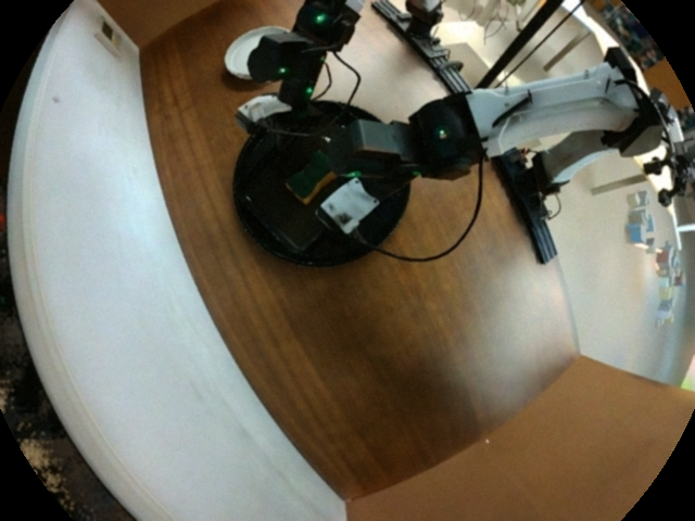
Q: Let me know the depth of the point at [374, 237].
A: 50.5 centimeters
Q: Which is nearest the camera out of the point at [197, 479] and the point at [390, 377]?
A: the point at [197, 479]
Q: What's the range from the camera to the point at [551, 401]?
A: 47.8 centimeters
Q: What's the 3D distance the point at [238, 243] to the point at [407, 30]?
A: 69.2 centimeters
